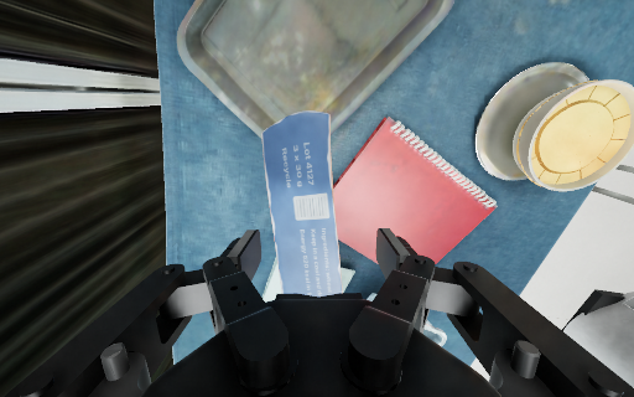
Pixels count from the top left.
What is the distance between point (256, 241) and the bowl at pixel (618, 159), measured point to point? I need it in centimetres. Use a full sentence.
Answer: distance from point (256, 241) to the bowl at pixel (618, 159) is roughly 40.6 centimeters
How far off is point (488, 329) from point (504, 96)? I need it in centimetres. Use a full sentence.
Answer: The straight-line distance between point (504, 96) and point (488, 329) is 32.1 centimeters.
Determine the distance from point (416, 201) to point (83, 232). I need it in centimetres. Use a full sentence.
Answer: The 3D distance between point (416, 201) and point (83, 232) comes to 47.8 centimeters.
